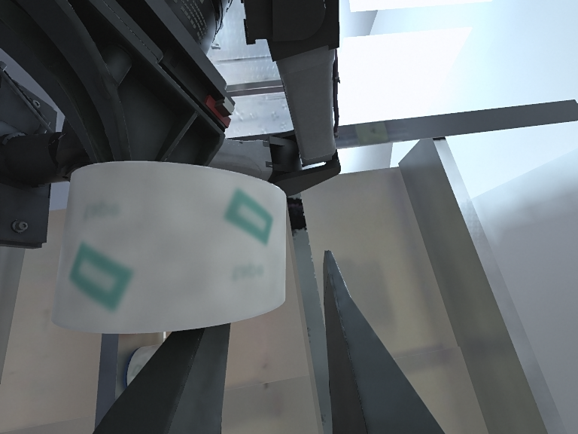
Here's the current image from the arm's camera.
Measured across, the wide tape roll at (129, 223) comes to 0.051 m.
